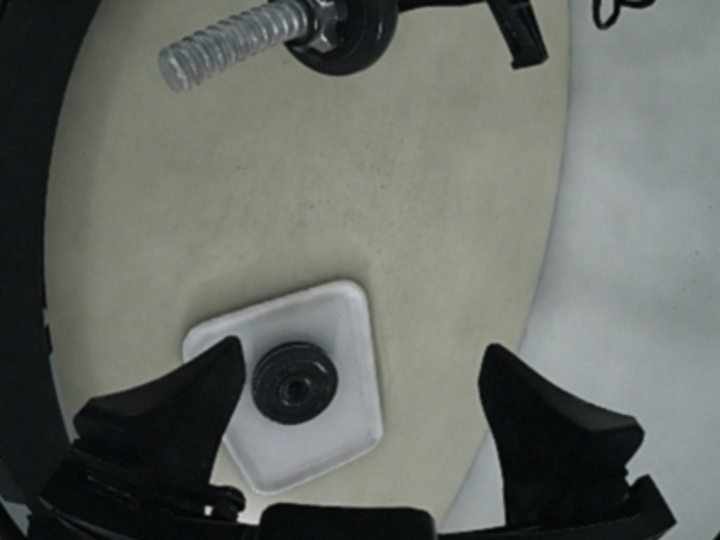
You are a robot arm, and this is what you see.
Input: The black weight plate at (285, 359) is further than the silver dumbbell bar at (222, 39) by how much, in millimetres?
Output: 184 millimeters.
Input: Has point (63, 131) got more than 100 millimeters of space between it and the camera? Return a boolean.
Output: True
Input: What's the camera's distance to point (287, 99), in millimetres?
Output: 265 millimeters.
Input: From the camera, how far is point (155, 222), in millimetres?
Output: 236 millimeters.
